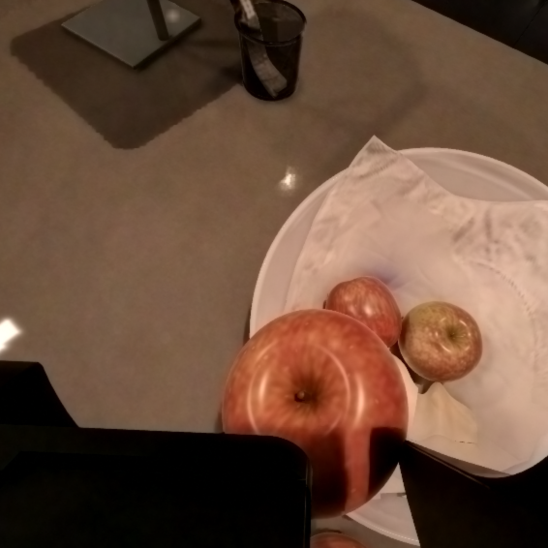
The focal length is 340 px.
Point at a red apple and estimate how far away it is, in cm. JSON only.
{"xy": [281, 369], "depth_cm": 13.8}
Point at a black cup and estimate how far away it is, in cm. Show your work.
Location: (278, 68)
Opposite edges: (240, 49), (301, 49)
Size in pixels = 301 - 240 = 61 px
Actual size ≈ 8.6 cm
Distance = focal length · actual size / size in pixels = 340 · 8.6 / 61 = 47.9 cm
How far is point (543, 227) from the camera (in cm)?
31.3
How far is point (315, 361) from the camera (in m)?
0.138
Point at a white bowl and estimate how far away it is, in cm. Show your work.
Location: (466, 176)
Opposite edges: (476, 199), (487, 156)
Size in pixels = √((487 - 476)² + (199 - 156)²) = 44 px
Actual size ≈ 4.4 cm
Distance = focal length · actual size / size in pixels = 340 · 4.4 / 44 = 34.0 cm
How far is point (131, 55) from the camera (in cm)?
52.7
